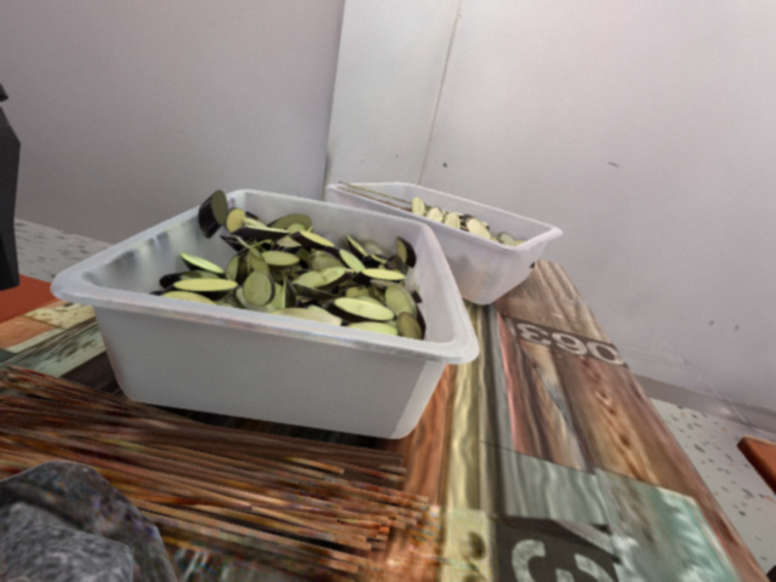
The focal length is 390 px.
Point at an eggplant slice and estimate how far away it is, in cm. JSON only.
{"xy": [343, 308], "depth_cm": 28.5}
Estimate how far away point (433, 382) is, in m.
0.24
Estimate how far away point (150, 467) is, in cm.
20.8
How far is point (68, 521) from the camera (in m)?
0.16
